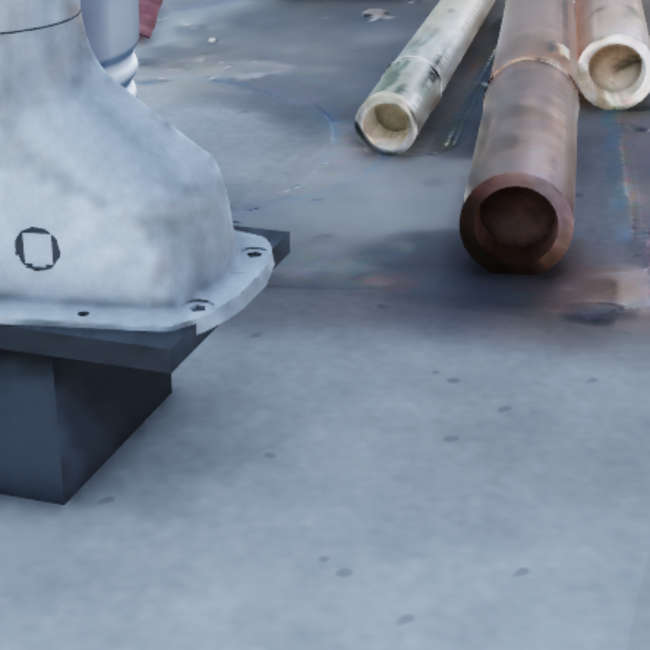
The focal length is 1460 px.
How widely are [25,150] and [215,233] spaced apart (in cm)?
10.9

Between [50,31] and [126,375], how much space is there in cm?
20.3

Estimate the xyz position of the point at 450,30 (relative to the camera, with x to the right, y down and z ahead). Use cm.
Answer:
(13.2, -31.1, 153.2)

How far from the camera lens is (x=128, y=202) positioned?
0.720 meters

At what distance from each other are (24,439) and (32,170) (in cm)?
14.5

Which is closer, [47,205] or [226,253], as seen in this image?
[47,205]

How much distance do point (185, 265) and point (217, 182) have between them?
6.1cm

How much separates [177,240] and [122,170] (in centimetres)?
4.5

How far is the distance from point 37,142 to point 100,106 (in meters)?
0.042

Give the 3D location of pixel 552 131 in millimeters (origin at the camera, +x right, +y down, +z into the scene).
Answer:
(180, -154, 1149)

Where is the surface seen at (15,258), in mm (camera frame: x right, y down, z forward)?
(-156, -34, 738)

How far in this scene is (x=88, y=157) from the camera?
28.52 inches

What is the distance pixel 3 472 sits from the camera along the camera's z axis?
0.781m

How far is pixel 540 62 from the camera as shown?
1315 mm

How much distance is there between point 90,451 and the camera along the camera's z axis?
798 millimetres

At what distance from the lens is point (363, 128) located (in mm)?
1323

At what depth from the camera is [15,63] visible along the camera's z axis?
722 millimetres

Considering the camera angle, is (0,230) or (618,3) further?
(618,3)

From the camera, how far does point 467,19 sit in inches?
62.97

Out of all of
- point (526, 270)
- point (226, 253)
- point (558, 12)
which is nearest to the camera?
point (226, 253)

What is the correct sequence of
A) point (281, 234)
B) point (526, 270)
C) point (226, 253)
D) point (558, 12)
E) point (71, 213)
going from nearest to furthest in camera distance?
point (71, 213) → point (226, 253) → point (281, 234) → point (526, 270) → point (558, 12)

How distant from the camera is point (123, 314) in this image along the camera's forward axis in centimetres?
73.0

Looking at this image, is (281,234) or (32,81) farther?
(281,234)
